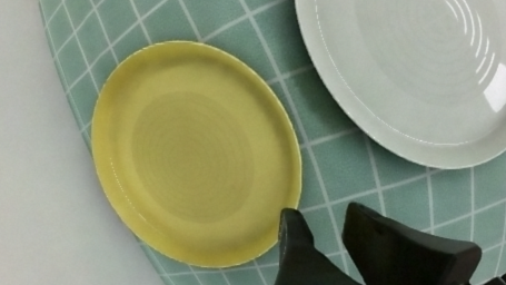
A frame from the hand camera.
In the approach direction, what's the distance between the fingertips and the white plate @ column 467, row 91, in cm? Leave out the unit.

0.9

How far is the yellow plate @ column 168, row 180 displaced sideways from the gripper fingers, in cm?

9.4 left

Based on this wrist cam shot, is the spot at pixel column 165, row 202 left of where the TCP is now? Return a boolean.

true

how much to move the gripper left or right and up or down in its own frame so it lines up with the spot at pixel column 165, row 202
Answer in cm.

10.0 left / 4.2 down

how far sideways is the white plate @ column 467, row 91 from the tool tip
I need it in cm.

10.8 right

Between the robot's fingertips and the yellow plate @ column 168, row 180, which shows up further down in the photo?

the robot's fingertips

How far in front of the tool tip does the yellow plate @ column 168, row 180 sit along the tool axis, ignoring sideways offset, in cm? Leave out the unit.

9.3

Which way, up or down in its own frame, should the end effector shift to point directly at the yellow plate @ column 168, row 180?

down

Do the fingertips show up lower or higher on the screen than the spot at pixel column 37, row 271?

higher

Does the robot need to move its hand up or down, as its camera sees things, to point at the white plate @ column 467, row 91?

up

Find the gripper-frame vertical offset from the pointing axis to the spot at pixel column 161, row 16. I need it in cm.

11.6 up

